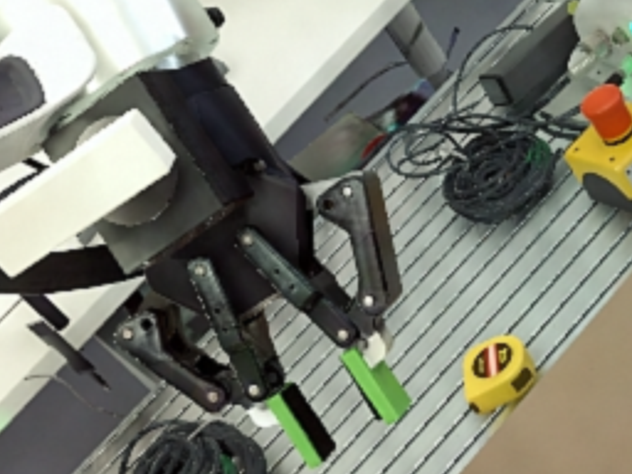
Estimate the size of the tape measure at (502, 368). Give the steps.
True span ≈ 6.0 cm
Edges: (464, 387), (530, 355)
Span in pixels = √((530 − 464)² + (387 − 355)²) = 73 px
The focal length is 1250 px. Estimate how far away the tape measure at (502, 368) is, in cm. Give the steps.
Distance from the camera = focal length × true span / span in pixels = 1250 × 6.0 / 73 = 102.7 cm
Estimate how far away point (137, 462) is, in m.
1.26
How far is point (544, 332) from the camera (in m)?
1.07
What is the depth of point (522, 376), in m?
1.02
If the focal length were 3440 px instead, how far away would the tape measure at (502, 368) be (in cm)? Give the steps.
Distance from the camera = focal length × true span / span in pixels = 3440 × 6.0 / 73 = 282.7 cm
